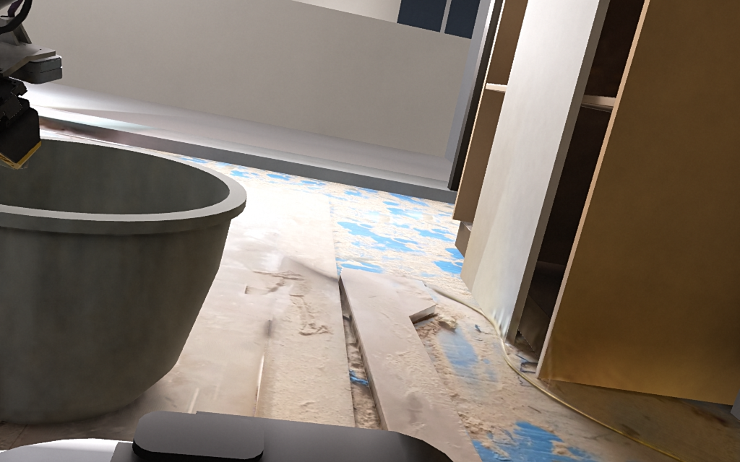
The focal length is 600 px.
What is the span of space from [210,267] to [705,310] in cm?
102.0

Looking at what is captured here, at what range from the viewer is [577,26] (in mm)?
1297

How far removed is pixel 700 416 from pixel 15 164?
51.00 inches

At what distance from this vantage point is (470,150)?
2.104m

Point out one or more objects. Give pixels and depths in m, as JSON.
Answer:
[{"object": "angled wooden offcut", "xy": [404, 356], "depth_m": 1.163}]

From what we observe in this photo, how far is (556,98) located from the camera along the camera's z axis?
1.347 meters

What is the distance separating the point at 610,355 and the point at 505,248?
36.4 centimetres

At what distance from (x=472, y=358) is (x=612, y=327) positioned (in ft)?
0.970

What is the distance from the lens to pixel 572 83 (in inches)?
50.14

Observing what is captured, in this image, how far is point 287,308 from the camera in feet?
4.288

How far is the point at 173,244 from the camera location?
0.723 meters

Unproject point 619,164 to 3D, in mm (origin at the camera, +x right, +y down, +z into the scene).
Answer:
(479, -128, 1152)

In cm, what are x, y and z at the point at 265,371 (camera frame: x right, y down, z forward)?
(-17.9, 24.0, 102.7)

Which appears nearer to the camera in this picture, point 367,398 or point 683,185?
point 367,398

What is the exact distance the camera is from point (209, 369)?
999mm

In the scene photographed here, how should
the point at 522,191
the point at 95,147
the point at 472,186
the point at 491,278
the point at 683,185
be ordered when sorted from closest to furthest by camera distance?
the point at 95,147
the point at 683,185
the point at 522,191
the point at 491,278
the point at 472,186

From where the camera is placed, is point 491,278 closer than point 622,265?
No

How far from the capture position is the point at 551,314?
1368 millimetres
